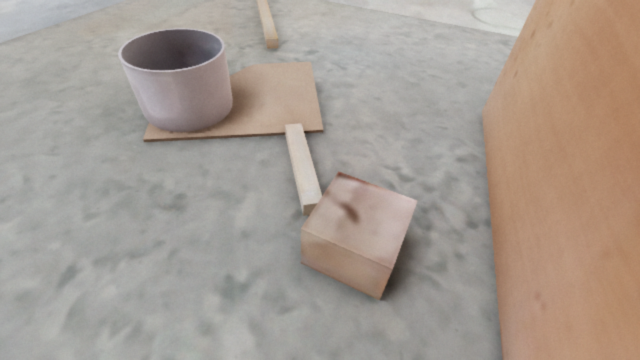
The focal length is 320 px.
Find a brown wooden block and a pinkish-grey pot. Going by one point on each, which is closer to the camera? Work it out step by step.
Brown wooden block: at (343, 238), depth: about 16.8 cm
Pinkish-grey pot: at (181, 64), depth: about 30.6 cm
Comparison: 16.8 < 30.6
Closer to the camera: brown wooden block
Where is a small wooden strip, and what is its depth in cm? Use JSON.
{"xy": [297, 145], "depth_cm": 25.6}
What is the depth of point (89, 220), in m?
0.212
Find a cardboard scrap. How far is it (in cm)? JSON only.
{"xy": [280, 94], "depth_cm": 30.6}
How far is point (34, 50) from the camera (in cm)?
37.1
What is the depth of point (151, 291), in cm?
18.1
